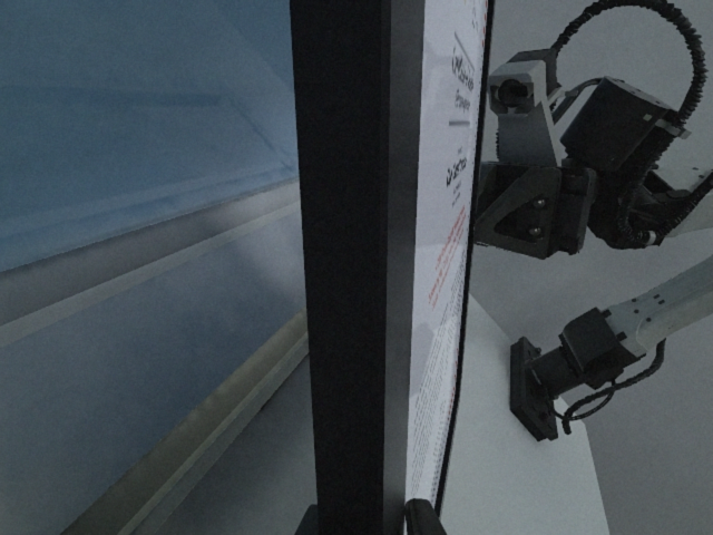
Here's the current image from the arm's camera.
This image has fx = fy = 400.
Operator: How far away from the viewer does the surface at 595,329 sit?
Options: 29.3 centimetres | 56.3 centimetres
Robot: 56.3 centimetres
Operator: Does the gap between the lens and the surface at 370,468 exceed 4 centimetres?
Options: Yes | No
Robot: Yes
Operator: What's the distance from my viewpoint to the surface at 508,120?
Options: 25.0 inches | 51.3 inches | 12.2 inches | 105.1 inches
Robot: 12.2 inches
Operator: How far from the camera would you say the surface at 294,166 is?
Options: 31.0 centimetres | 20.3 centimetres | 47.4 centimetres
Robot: 47.4 centimetres
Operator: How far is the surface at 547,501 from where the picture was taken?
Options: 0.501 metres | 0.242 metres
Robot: 0.501 metres
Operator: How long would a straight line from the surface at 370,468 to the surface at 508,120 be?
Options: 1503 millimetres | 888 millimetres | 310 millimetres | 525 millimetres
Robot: 310 millimetres
